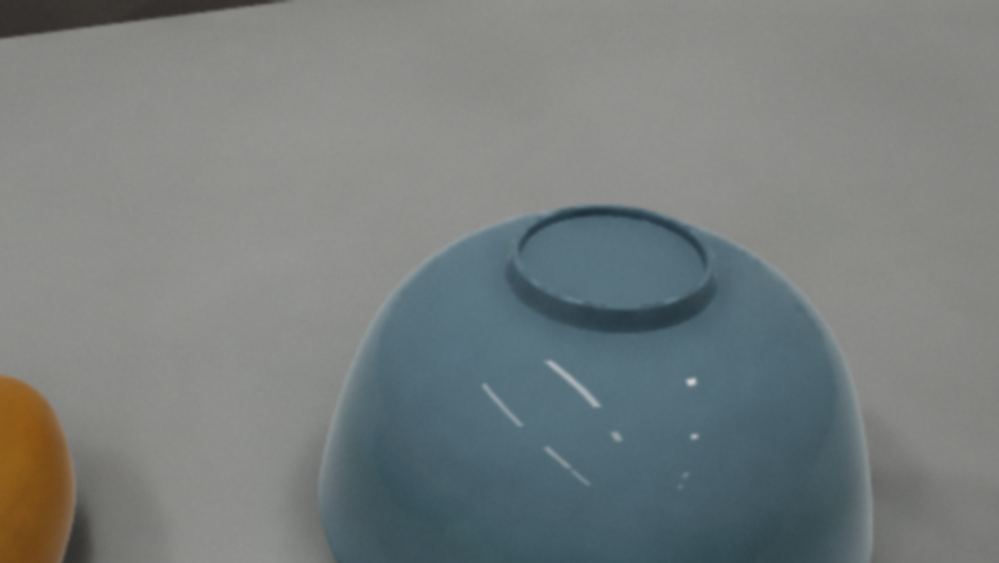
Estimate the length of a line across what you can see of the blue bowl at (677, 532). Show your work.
Physical size ~ 13.1 cm
Edges: (325, 454), (868, 454)
Size in the image = 868 - 325 = 543 px
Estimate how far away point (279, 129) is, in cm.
52.0
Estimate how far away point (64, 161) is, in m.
0.50
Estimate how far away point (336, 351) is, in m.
0.39
